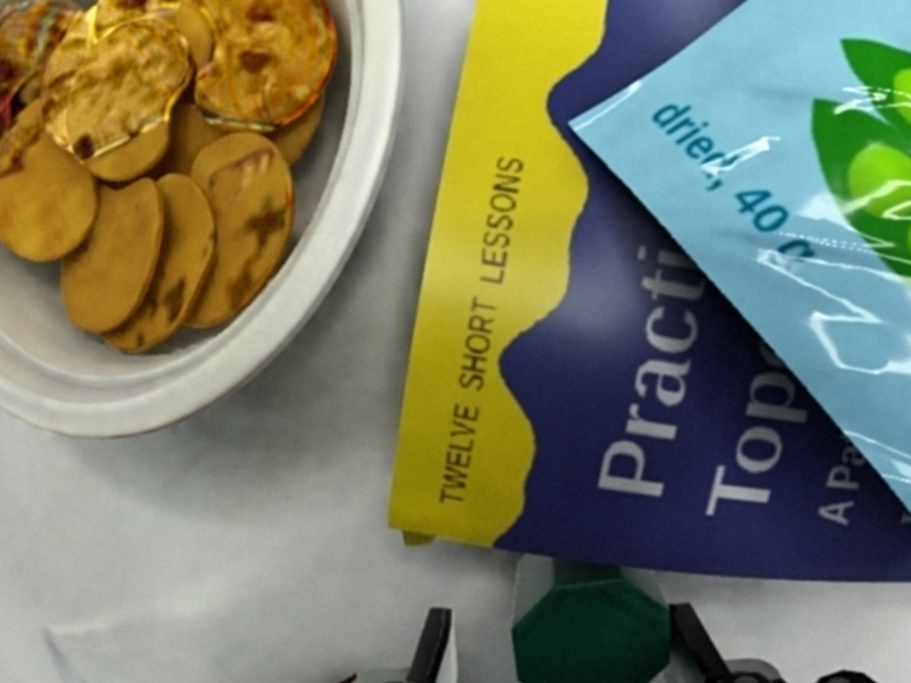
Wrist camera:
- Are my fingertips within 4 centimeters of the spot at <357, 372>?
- No
